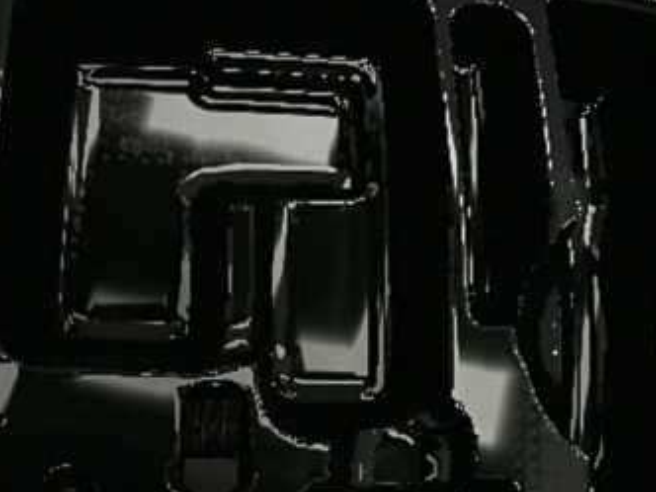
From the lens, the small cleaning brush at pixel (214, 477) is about 15.3 centimetres away.
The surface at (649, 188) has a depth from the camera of 21.6 centimetres.
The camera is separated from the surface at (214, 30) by 19.6 centimetres.
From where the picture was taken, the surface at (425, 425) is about 17.2 centimetres away.
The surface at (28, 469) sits 14.3 centimetres from the camera.
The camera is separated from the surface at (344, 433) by 16.7 centimetres.
